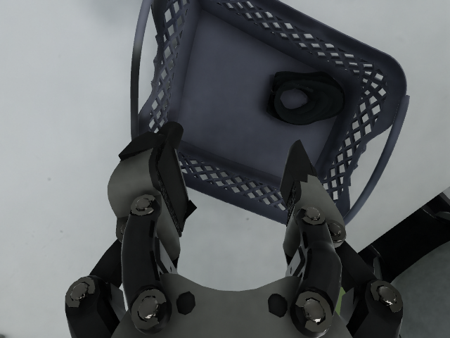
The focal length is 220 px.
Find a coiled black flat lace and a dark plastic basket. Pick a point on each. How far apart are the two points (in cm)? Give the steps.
Coiled black flat lace: at (326, 94), depth ≈ 20.4 cm
Dark plastic basket: at (214, 127), depth ≈ 23.6 cm
Difference across the image ≈ 11.0 cm
Depth difference = 23.6 - 20.4 = 3.2 cm
Straight-line distance = sqrt(difference across the image^2 + depth difference^2) = sqrt(11.0^2 + 3.2^2) = 11.5 cm
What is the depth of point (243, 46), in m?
0.207
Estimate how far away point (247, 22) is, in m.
0.183
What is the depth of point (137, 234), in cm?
6.8
